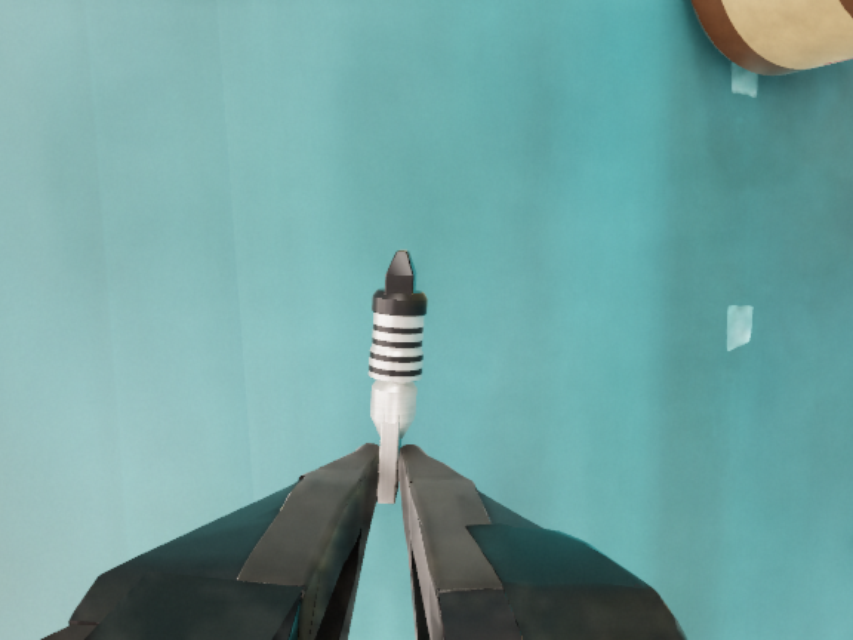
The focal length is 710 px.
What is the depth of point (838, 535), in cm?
30.8
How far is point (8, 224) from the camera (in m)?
0.190
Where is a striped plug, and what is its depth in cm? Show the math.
Position in the image: (397, 351)
Edges: (389, 503), (402, 250)
Size in pixels = √((402 - 389)² + (503 - 250)²) = 253 px
Real size ≈ 5.5 cm
Distance = focal length · real size / size in pixels = 710 · 5.5 / 253 = 15.4 cm
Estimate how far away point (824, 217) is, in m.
0.281
